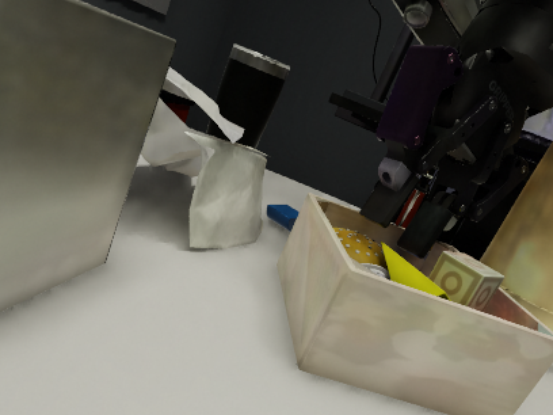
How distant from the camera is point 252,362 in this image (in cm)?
22.9

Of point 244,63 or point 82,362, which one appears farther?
point 244,63

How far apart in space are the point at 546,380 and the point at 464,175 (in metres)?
0.184

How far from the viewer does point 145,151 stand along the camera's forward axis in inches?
13.77

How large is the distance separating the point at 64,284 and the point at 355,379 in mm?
161

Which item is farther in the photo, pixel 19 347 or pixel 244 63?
pixel 244 63

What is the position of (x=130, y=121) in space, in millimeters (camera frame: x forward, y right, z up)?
(217, -70, 41)

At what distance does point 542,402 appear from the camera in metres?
0.324

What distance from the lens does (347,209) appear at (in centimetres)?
34.8

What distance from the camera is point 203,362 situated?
214mm

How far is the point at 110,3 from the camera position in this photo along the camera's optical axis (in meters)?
1.846

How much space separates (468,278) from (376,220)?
63 millimetres

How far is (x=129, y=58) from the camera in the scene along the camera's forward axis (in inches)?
7.67

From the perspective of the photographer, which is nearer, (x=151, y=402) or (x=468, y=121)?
(x=151, y=402)

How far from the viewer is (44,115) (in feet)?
0.533

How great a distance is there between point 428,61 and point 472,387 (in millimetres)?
183

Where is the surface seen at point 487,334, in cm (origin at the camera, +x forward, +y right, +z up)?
(24.2, 11.0, -6.7)

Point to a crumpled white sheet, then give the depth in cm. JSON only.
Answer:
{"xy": [190, 152], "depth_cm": 38.3}
